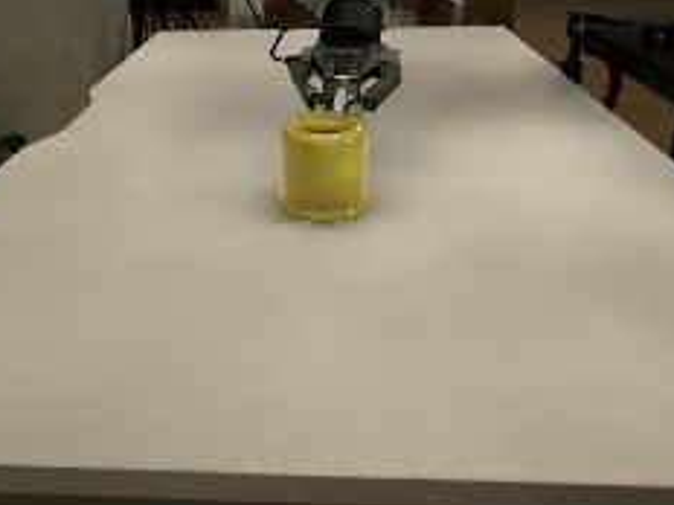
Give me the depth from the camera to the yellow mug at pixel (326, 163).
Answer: about 0.592 metres
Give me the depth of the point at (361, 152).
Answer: about 0.607 metres
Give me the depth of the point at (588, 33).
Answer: about 1.060 metres
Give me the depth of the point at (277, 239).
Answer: about 0.598 metres
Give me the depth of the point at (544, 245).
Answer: about 0.597 metres
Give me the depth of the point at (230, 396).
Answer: about 0.432 metres
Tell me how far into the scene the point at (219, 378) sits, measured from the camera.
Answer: about 0.445 metres
